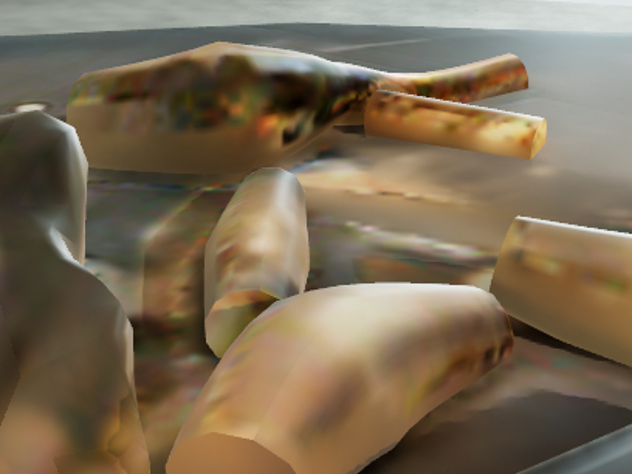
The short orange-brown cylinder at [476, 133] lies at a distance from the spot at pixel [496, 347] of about 69 millimeters.
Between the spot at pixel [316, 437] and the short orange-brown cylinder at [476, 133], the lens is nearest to the spot at pixel [316, 437].
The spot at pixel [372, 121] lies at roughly 192 millimeters from the camera.
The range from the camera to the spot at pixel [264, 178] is 156 millimeters.
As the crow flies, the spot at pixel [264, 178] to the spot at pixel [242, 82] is 25 millimeters.
